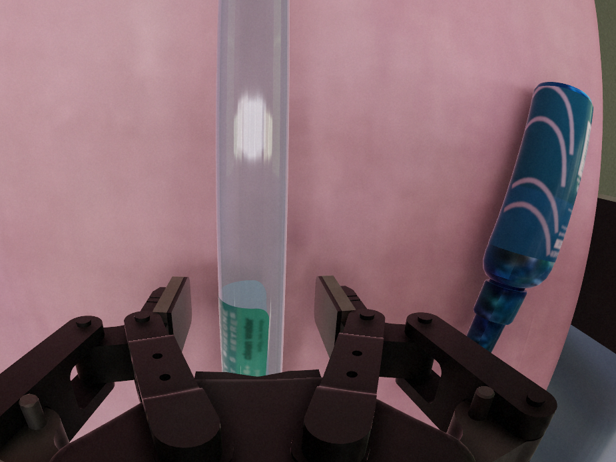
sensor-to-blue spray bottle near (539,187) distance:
15.2 cm
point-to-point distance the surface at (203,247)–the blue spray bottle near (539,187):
16.3 cm
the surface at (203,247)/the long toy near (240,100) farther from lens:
the surface at (203,247)
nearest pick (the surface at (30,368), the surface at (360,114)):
the surface at (30,368)
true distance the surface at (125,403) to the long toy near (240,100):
17.9 cm
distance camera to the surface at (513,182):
16.7 cm
